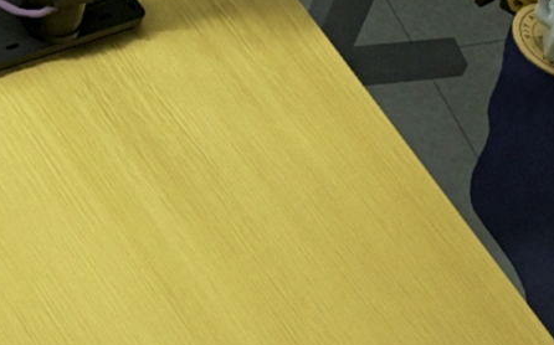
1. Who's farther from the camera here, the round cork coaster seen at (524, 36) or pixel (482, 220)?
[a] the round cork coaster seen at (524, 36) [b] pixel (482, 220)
b
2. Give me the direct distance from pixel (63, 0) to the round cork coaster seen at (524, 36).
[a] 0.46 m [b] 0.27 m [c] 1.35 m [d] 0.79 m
a
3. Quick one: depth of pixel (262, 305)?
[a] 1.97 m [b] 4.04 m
a
